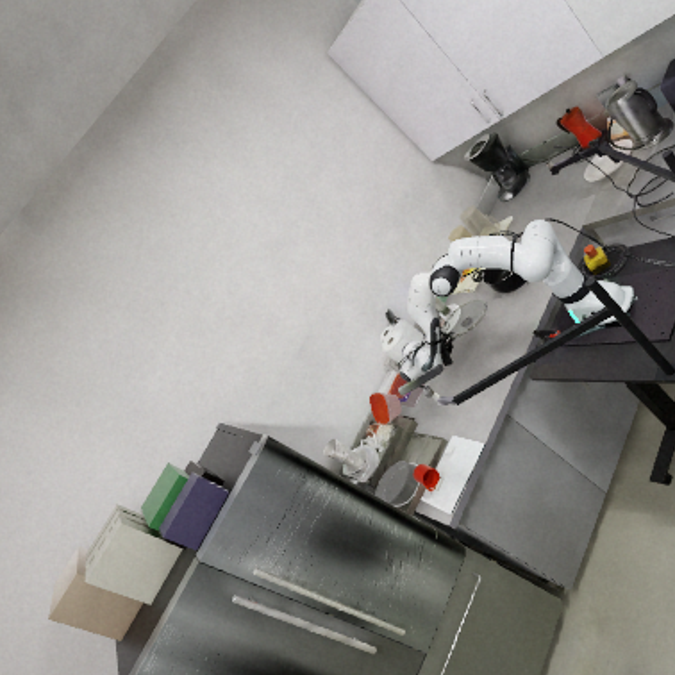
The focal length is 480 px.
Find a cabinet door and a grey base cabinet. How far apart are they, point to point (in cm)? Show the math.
Cabinet door: at (481, 22), depth ≈ 191.4 cm
Grey base cabinet: at (527, 502), depth ≈ 205.8 cm
Gap across the image ≈ 194.9 cm
Depth gap = 205.8 - 191.4 = 14.4 cm
Straight-line distance = √(gap across the image² + depth gap²) = √(194.9² + 14.4²) = 195.4 cm
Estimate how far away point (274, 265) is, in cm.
227.8
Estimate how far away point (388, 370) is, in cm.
259.7
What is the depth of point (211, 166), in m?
2.133
